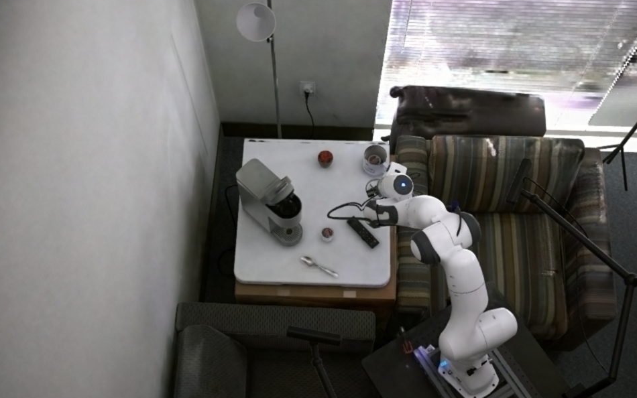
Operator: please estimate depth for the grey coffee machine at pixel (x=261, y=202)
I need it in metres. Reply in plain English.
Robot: About 2.85 meters.
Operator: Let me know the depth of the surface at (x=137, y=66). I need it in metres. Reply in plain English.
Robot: 2.27 meters.
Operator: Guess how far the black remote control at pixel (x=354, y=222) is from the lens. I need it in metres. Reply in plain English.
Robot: Roughly 3.11 meters from the viewpoint.
